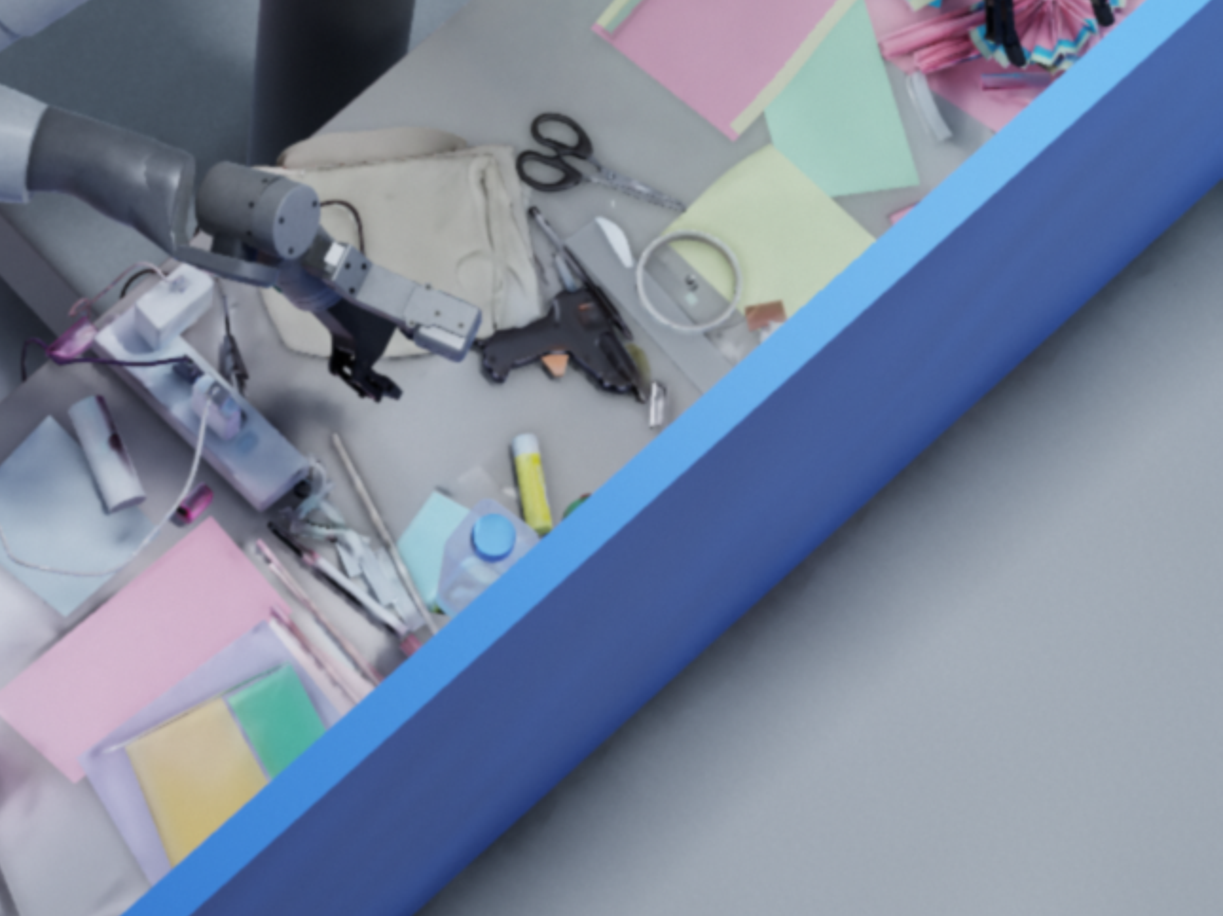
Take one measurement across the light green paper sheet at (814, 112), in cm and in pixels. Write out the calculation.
Actual size ~ 10.9 cm
Opposite edges: (767, 127), (890, 90)
Size in the image = sqrt((890 - 767)**2 + (127 - 90)**2) = 128 px
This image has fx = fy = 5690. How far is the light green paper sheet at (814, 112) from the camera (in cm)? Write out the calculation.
Depth = focal length * actual size / size in the image = 5690 * 10.9 / 128 = 484.5 cm
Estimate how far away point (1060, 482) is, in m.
4.616
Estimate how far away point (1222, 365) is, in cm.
466.0
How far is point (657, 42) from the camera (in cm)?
472.3
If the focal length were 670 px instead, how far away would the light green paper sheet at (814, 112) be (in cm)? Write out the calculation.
Depth = focal length * actual size / size in the image = 670 * 10.9 / 128 = 57.1 cm
